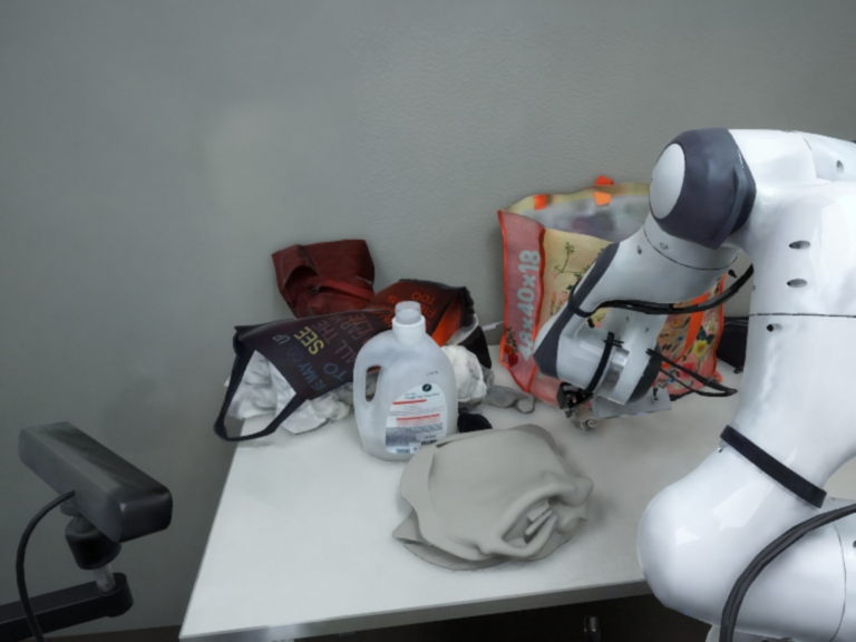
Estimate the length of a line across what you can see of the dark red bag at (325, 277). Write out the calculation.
Actual size ~ 22.1 cm
Opposite edges: (277, 284), (374, 271)
Size in the image = sqrt((374 - 277)**2 + (284 - 271)**2) = 98 px
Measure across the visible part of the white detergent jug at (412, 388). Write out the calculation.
Actual size ~ 19.0 cm
Opposite edges: (353, 391), (456, 387)
Size in the image = sqrt((456 - 353)**2 + (391 - 387)**2) = 103 px
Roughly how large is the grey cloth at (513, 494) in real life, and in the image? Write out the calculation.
Actual size ~ 28.3 cm
Opposite edges: (412, 509), (592, 483)
Size in the image = sqrt((592 - 412)**2 + (509 - 483)**2) = 182 px
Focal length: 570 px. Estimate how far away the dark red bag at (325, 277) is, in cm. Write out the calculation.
Distance = focal length * actual size / size in the image = 570 * 22.1 / 98 = 128.5 cm
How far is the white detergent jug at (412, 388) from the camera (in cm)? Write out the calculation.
Distance = focal length * actual size / size in the image = 570 * 19.0 / 103 = 105.1 cm
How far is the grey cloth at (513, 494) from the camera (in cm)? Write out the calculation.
Distance = focal length * actual size / size in the image = 570 * 28.3 / 182 = 88.6 cm
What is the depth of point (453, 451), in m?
0.999
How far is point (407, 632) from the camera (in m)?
1.781
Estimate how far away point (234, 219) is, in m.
1.305
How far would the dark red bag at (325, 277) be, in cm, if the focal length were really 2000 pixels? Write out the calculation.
Distance = focal length * actual size / size in the image = 2000 * 22.1 / 98 = 451.0 cm
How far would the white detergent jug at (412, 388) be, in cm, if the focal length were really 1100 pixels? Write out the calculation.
Distance = focal length * actual size / size in the image = 1100 * 19.0 / 103 = 202.9 cm
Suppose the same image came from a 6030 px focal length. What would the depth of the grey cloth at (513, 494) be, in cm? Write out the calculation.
Distance = focal length * actual size / size in the image = 6030 * 28.3 / 182 = 937.6 cm
